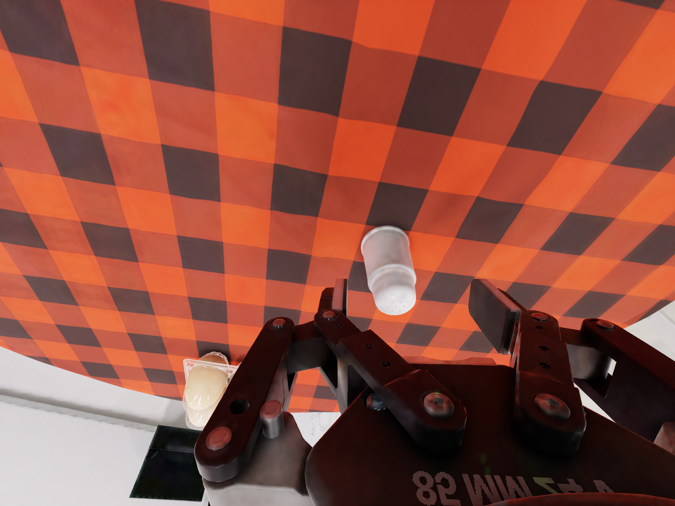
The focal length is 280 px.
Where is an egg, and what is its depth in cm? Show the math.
Location: (202, 379)
Edges: (187, 377), (219, 378)
Size in the image = sqrt((219 - 187)^2 + (378 - 377)^2) = 32 px
Actual size: about 3.6 cm
Distance = focal length * actual size / size in the image = 280 * 3.6 / 32 = 31.5 cm
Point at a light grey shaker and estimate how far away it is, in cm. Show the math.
Location: (390, 245)
Edges: (366, 275), (413, 265)
Size in the image = sqrt((413 - 366)^2 + (275 - 265)^2) = 48 px
Actual size: about 3.6 cm
Distance = focal length * actual size / size in the image = 280 * 3.6 / 48 = 21.0 cm
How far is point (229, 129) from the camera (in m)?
0.196
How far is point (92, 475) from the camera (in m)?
0.820
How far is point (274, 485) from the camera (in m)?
0.062
